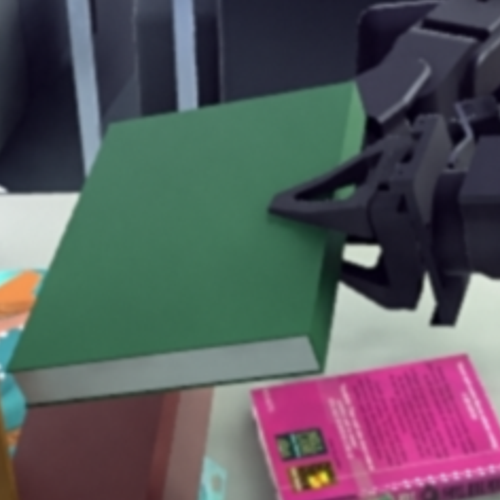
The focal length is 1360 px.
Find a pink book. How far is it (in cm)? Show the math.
Pixel: (407, 454)
Endpoints: (264, 461), (497, 419)
Size in pixels = √((497 - 264)² + (461 - 419)²) = 237 px
Actual size ≈ 24.2 cm
Depth = focal length × actual size / size in pixels = 1360 × 24.2 / 237 = 138.9 cm
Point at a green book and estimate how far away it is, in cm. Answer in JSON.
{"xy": [151, 276], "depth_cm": 74.8}
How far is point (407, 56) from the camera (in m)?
1.075
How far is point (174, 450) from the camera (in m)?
0.831
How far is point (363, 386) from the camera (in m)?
1.416
